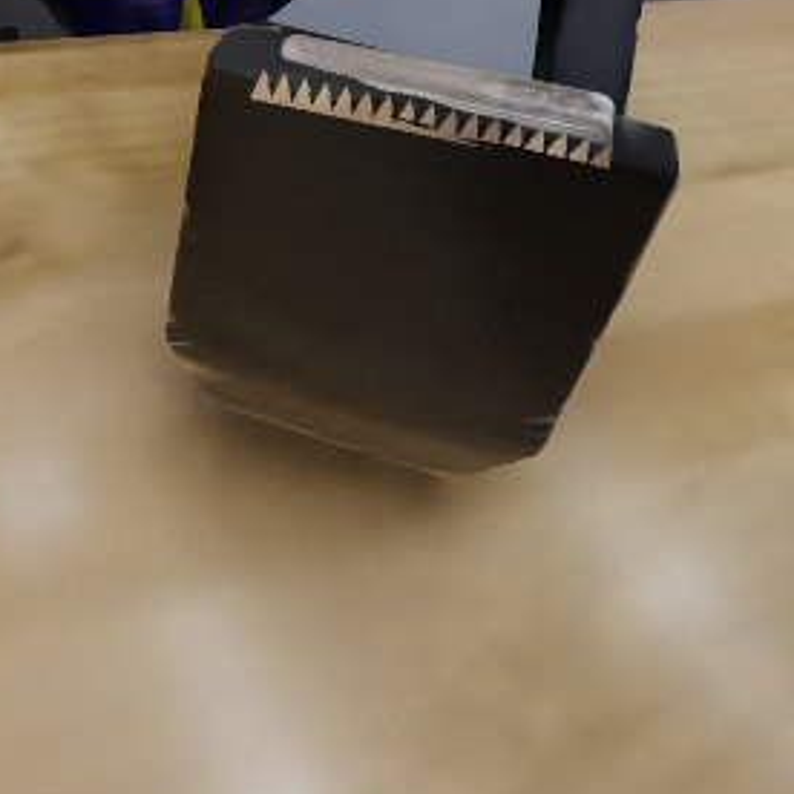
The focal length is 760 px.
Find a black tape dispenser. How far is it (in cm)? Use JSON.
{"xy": [435, 185], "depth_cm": 5.5}
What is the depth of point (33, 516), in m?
0.100
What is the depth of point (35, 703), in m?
0.087
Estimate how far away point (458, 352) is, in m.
0.071
